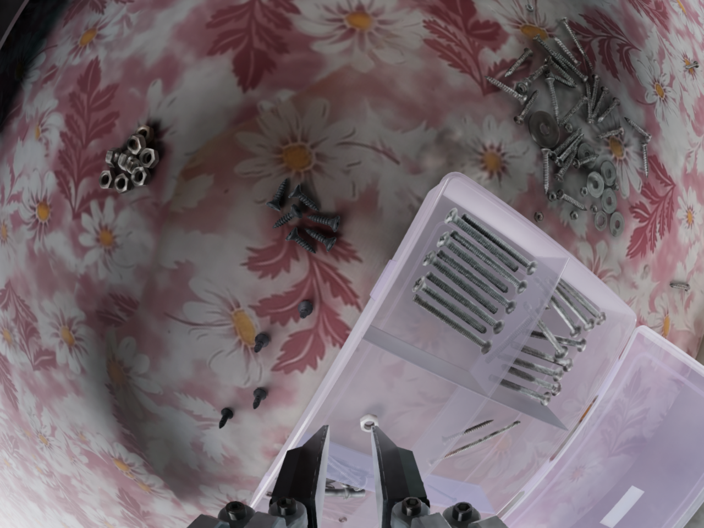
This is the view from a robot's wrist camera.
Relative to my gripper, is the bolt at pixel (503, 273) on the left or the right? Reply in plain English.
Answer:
In this image, the bolt at pixel (503, 273) sits on the gripper's right.
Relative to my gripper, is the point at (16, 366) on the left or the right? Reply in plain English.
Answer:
In this image, the point at (16, 366) sits on the gripper's left.
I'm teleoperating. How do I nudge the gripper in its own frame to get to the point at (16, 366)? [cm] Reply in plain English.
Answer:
The hand-frame displacement from the fingertips to the point at (16, 366) is 29.8 centimetres to the left, 1.5 centimetres down and 3.2 centimetres forward.
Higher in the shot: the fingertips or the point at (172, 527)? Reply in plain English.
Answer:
The fingertips are higher in the shot.
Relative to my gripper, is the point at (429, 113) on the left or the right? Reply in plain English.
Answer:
In this image, the point at (429, 113) sits on the gripper's right.
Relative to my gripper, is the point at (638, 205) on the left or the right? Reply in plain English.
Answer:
In this image, the point at (638, 205) sits on the gripper's right.
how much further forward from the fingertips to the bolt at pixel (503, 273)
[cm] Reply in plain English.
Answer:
Looking down the gripper's axis, the fingertips are behind the bolt at pixel (503, 273) by 2.7 centimetres.
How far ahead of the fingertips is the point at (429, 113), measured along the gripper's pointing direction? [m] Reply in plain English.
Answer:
The remaining forward travel before the fingers are even with the point at (429, 113) is 0.020 metres.
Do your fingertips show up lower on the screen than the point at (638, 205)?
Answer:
Yes.
